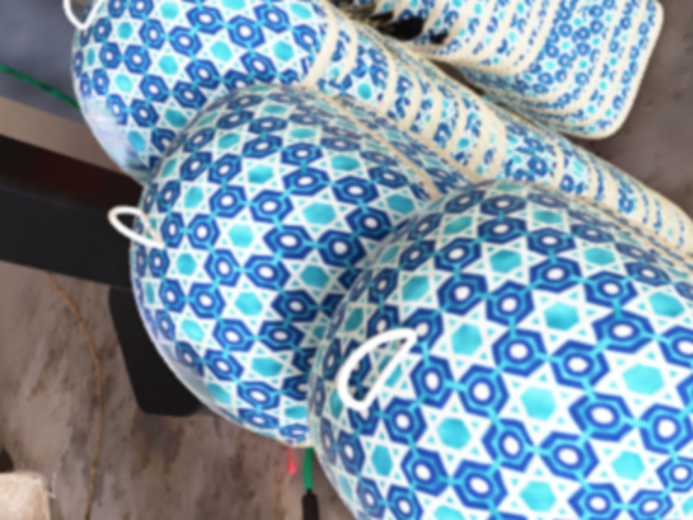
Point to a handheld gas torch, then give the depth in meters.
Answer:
(310,504), 1.482 meters

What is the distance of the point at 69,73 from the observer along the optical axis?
86.09 inches

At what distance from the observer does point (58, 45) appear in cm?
215.0

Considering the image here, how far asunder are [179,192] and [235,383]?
0.410 ft

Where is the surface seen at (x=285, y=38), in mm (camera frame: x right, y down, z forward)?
(-47, -173, 678)

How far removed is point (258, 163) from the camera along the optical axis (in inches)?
21.29

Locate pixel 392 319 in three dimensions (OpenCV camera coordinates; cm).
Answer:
(2.2, 2.8, 40.9)

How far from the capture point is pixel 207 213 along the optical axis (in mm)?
533

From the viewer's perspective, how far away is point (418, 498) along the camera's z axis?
1.281 ft

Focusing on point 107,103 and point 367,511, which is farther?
point 107,103

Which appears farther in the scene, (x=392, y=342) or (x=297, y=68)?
(x=297, y=68)

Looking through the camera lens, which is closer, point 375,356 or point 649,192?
point 375,356

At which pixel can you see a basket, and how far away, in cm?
[619, 390], 36.6 cm

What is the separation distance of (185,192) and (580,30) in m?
0.764

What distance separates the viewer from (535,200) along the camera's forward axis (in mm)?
444

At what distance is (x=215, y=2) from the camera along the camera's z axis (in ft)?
2.182

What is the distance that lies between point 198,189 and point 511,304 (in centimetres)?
23.7

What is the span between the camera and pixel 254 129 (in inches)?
22.19

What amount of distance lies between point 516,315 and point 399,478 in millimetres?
91
